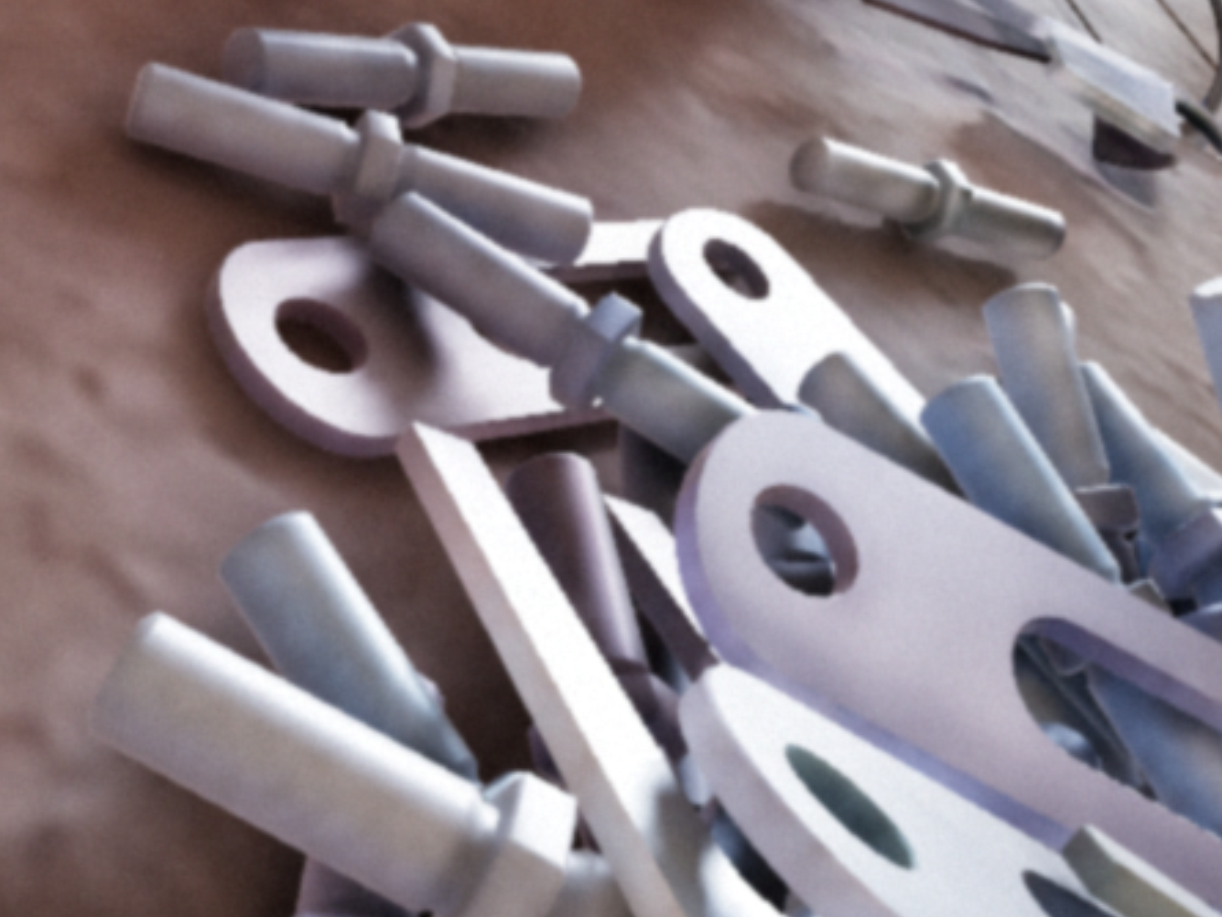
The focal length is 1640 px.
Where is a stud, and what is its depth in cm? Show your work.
Location: (377, 171)
Endpoints: (129, 101), (590, 233)
Span in pixels = sqrt((590 - 129)^2 + (233 - 101)^2) = 480 px
Real span: about 5.1 cm
Depth = focal length * real span / span in pixels = 1640 * 5.1 / 480 = 17.4 cm
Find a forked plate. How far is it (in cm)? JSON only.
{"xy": [907, 652], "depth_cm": 12.5}
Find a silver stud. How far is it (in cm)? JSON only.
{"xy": [232, 709], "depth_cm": 9.1}
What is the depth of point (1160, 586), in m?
0.172
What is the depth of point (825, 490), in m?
0.131
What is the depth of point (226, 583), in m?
0.115
